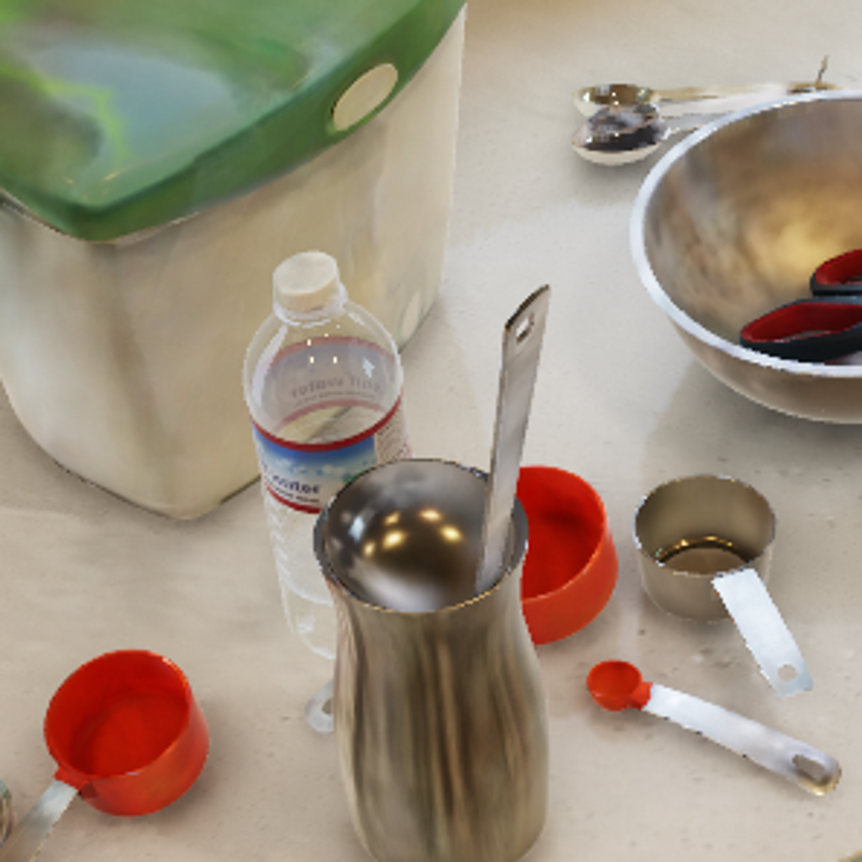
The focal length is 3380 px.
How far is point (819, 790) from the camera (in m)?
1.36
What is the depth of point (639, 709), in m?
1.39
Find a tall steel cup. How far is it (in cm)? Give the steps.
Pixel: (486, 770)
Endpoints: (331, 692), (539, 670)
Size in pixels = sqrt((539 - 331)**2 + (692 - 670)**2) = 209 px
Actual size ~ 8.0 cm
Depth = focal length * actual size / size in pixels = 3380 * 8.0 / 209 = 129.4 cm
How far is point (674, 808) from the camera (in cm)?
135.8
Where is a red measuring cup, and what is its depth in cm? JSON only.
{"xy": [140, 764], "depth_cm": 138.0}
